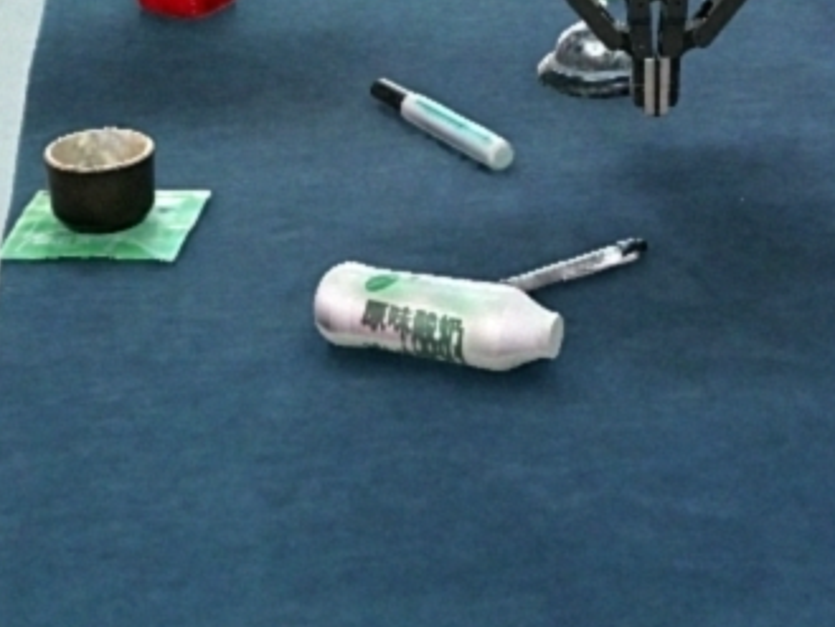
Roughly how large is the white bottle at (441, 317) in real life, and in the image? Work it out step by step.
Actual size ≈ 10.9 cm
Edge pixels: (314, 298), (532, 332)
Size in pixels = √((532 − 314)² + (332 − 298)²) = 221 px
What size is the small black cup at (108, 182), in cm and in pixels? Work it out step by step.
Actual size ≈ 5.6 cm
Edge pixels: (48, 182), (154, 182)
Size in pixels = 154 − 48 = 106 px
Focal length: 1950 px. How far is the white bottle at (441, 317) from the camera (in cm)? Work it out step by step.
Distance from the camera = focal length × actual size / size in pixels = 1950 × 10.9 / 221 = 96.2 cm
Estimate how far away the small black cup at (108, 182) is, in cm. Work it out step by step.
Distance from the camera = focal length × actual size / size in pixels = 1950 × 5.6 / 106 = 103.0 cm
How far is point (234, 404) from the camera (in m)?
0.905
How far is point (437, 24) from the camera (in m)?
1.421
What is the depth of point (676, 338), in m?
0.960
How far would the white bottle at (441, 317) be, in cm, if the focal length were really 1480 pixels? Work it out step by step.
Distance from the camera = focal length × actual size / size in pixels = 1480 × 10.9 / 221 = 73.0 cm
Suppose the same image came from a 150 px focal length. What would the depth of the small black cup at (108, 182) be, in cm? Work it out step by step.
Distance from the camera = focal length × actual size / size in pixels = 150 × 5.6 / 106 = 7.9 cm
